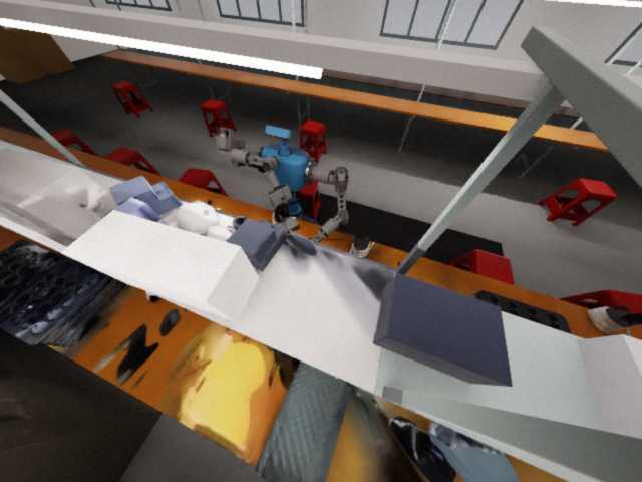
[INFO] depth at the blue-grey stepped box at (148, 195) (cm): 82
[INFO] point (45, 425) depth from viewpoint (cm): 86
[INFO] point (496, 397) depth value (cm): 56
